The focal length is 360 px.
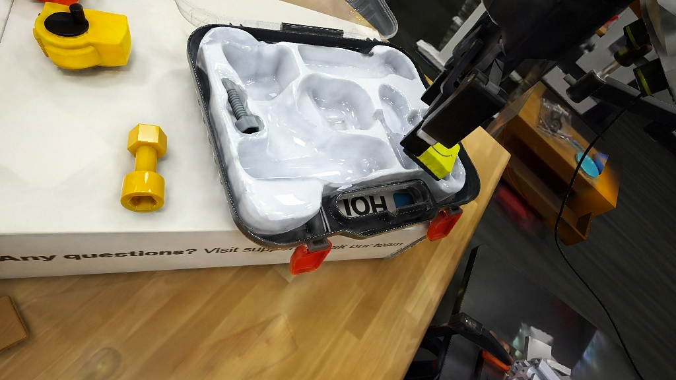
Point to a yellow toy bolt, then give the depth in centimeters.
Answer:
[140,185], 25.8 centimeters

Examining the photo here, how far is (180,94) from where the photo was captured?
1.136 ft

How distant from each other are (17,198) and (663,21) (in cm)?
41.8

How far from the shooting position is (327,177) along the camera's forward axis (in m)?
0.355

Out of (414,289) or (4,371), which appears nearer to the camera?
(4,371)

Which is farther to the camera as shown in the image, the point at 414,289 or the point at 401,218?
the point at 414,289

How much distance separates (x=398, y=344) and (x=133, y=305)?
0.981ft

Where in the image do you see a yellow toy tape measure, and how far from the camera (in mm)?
(109, 38), 300 mm

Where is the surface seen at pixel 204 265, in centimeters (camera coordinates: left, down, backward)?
(14.1, 8.0, -38.0)

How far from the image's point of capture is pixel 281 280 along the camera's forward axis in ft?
1.373

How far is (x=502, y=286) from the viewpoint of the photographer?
550 millimetres

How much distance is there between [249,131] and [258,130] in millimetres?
10

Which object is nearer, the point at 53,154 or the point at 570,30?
the point at 570,30

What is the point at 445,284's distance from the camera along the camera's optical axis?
517 millimetres

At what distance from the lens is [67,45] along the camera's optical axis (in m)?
0.285

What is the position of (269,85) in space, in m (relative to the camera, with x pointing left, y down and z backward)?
(0.072, -0.110, -0.378)

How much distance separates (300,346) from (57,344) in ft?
0.726

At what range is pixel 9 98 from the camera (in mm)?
279

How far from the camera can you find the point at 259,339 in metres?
0.379
